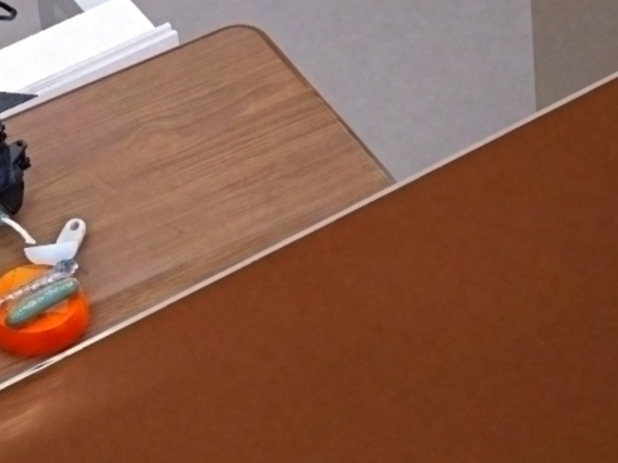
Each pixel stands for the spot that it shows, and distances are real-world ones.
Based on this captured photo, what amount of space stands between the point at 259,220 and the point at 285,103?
15.7 cm

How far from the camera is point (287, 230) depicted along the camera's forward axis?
155.91 inches

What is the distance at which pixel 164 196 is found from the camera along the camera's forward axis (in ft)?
13.14

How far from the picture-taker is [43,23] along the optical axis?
14.494ft

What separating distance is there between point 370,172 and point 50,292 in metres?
0.34

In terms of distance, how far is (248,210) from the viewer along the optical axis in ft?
13.07

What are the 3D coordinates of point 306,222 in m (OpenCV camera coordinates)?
(-0.002, -0.009, 3.966)

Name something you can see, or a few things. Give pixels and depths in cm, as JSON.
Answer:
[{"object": "green cucumber", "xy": [38, 300], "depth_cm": 385.4}]

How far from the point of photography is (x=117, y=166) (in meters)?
4.04

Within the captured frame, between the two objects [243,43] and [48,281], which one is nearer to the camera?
[48,281]

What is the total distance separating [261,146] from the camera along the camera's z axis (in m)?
4.04

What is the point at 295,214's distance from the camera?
397.5cm

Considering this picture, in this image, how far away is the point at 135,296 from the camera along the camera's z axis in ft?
12.84

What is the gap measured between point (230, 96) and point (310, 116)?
8.2 cm

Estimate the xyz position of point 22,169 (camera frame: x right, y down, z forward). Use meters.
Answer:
(-0.262, -0.057, 3.968)

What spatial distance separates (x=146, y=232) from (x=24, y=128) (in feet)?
0.62
